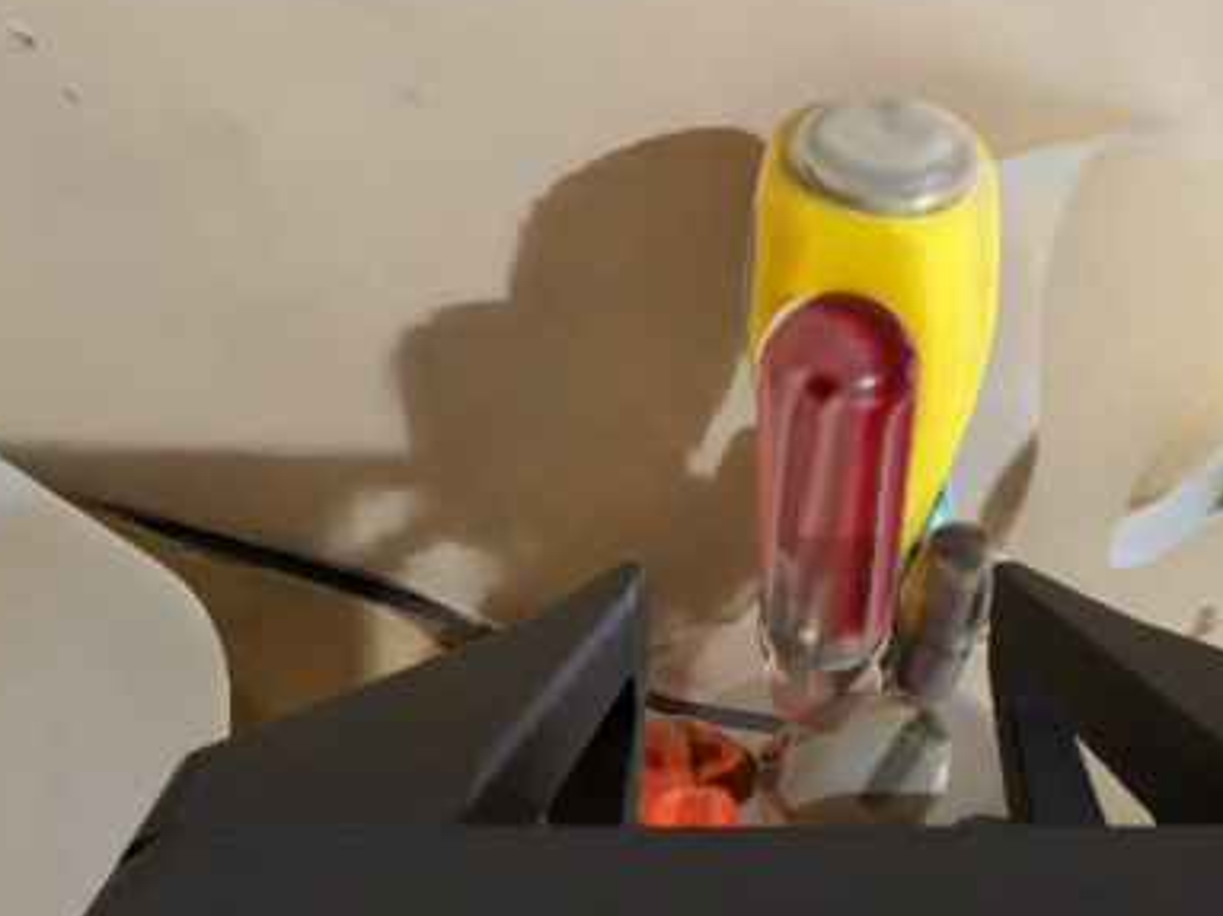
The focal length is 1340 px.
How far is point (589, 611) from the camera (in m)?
0.125
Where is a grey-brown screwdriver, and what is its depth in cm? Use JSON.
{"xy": [959, 553], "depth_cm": 21.1}
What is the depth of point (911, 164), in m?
0.171
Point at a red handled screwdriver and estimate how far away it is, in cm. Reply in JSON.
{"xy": [831, 390], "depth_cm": 15.2}
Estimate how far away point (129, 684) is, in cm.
20.3
